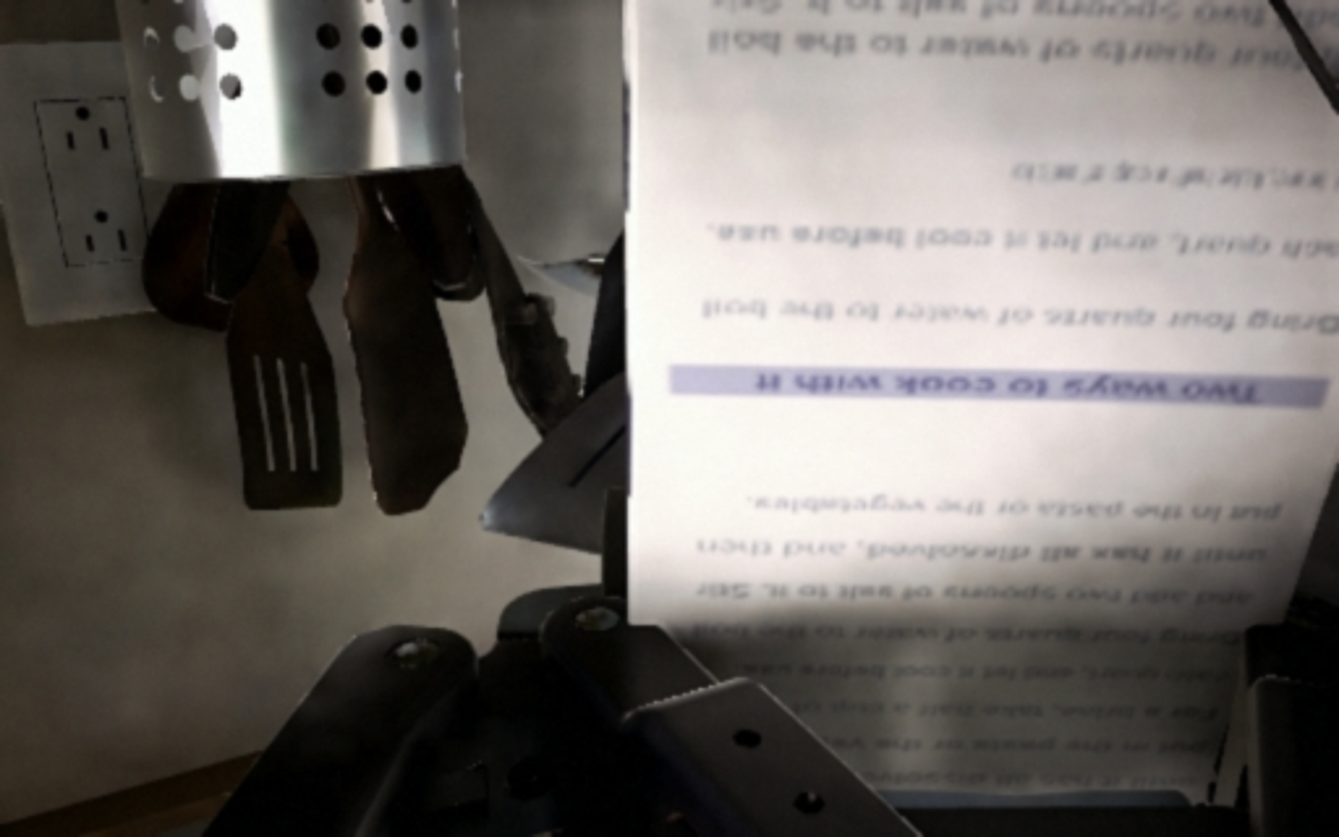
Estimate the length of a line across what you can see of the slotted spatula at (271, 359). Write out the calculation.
Real size ≈ 4.3 cm
Edges: (227, 365), (331, 353)
Size in pixels = √((331 − 227)² + (365 − 353)²) = 105 px
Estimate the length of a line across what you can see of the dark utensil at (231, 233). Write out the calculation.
Real size ≈ 2.1 cm
Edges: (209, 226), (266, 245)
Size in pixels = √((266 − 209)² + (245 − 226)²) = 60 px
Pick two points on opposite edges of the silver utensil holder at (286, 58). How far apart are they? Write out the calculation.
Real size ≈ 11.3 cm
Edges: (130, 91), (462, 91)
Size in pixels = 462 − 130 = 332 px
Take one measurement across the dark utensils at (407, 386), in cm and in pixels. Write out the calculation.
Real size ≈ 12.2 cm
Edges: (376, 188), (427, 504)
Size in pixels = √((427 − 376)² + (504 − 188)²) = 320 px
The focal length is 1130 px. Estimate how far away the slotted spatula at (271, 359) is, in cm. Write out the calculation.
Distance = focal length × real size ÷ size in pixels = 1130 × 4.3 ÷ 105 = 46.3 cm
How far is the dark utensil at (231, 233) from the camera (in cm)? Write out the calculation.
Distance = focal length × real size ÷ size in pixels = 1130 × 2.1 ÷ 60 = 39.5 cm
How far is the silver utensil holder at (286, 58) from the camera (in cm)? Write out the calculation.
Distance = focal length × real size ÷ size in pixels = 1130 × 11.3 ÷ 332 = 38.5 cm
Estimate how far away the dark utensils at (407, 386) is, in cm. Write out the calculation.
Distance = focal length × real size ÷ size in pixels = 1130 × 12.2 ÷ 320 = 43.1 cm
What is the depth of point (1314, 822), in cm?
8.3
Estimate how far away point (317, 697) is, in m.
0.10
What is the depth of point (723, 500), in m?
0.11
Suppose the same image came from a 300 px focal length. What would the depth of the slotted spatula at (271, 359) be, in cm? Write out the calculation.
Distance = focal length × real size ÷ size in pixels = 300 × 4.3 ÷ 105 = 12.3 cm
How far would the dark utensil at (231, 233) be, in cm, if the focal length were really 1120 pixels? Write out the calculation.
Distance = focal length × real size ÷ size in pixels = 1120 × 2.1 ÷ 60 = 39.2 cm
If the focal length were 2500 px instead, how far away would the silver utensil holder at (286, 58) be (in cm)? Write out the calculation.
Distance = focal length × real size ÷ size in pixels = 2500 × 11.3 ÷ 332 = 85.1 cm
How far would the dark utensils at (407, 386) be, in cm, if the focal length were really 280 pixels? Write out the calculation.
Distance = focal length × real size ÷ size in pixels = 280 × 12.2 ÷ 320 = 10.7 cm
